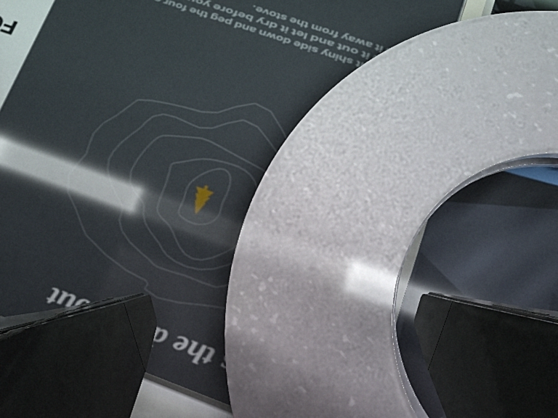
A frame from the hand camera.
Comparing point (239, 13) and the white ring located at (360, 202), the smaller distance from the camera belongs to the white ring located at (360, 202).
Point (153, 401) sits 138 mm from the camera.
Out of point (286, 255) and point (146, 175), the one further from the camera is point (146, 175).
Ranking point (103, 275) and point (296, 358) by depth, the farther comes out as point (103, 275).
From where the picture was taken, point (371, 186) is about 131 mm away.
